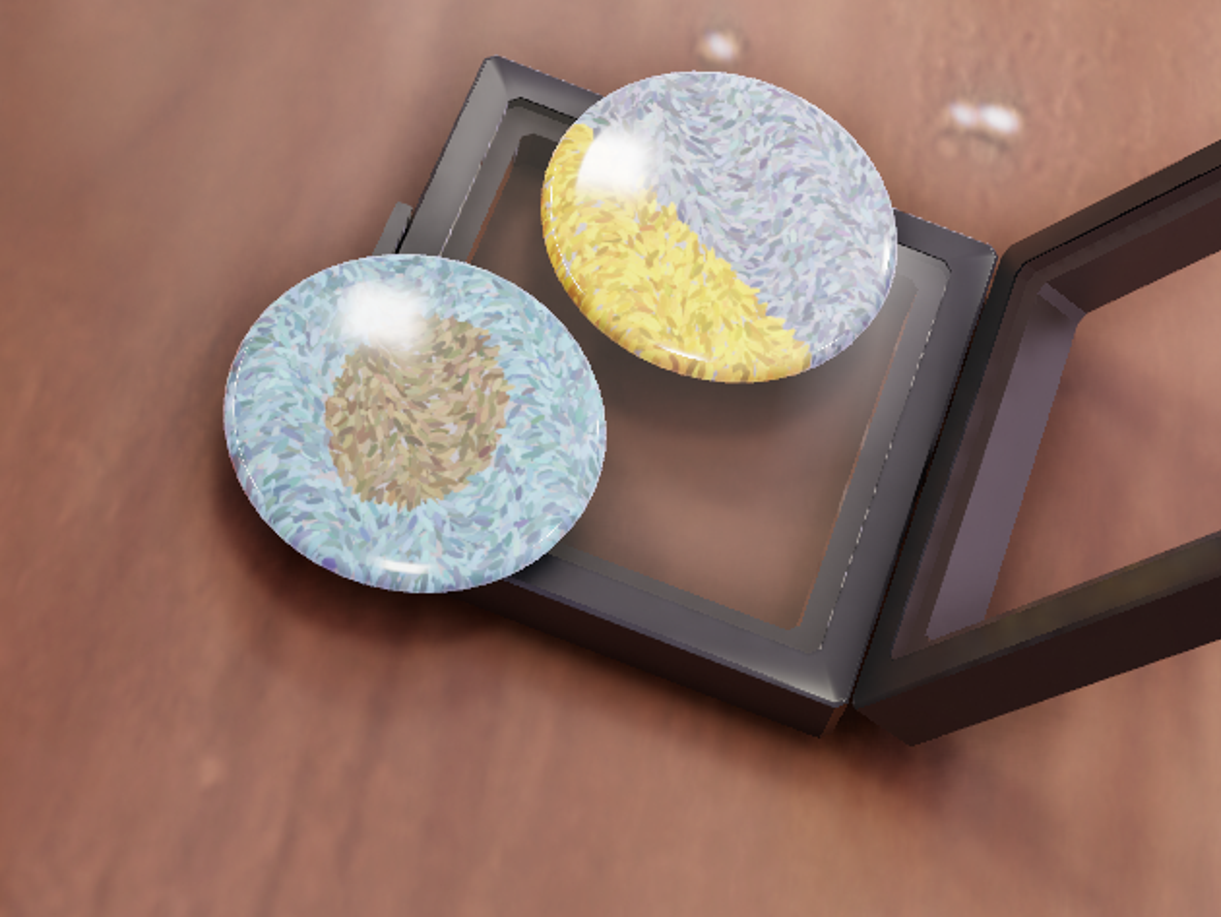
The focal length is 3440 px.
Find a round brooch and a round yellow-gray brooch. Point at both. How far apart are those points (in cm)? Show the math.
Round brooch: at (423, 410), depth: about 39.3 cm
Round yellow-gray brooch: at (751, 285), depth: about 41.1 cm
Gap in the image plane: about 4.0 cm
Depth gap = 41.1 - 39.3 = 1.8 cm
Distance = sqrt(gap in the image plane^2 + depth gap^2) = sqrt(4.0^2 + 1.8^2) = 4.4 cm
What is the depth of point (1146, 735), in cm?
40.8
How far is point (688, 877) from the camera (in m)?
0.387
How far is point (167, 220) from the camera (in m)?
0.416
